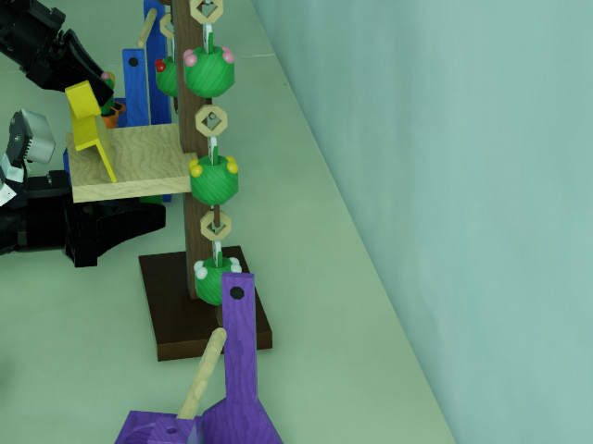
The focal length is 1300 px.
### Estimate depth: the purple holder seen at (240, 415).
approximately 942 mm

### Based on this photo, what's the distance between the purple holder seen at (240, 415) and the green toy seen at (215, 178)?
approximately 182 mm

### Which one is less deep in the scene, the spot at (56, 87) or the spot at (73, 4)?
the spot at (56, 87)

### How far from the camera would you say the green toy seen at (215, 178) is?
approximately 992 mm

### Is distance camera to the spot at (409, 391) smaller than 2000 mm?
yes

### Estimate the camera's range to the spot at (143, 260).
approximately 1251 mm

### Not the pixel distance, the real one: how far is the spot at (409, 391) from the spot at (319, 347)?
approximately 102 mm

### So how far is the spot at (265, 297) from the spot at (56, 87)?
approximately 342 mm

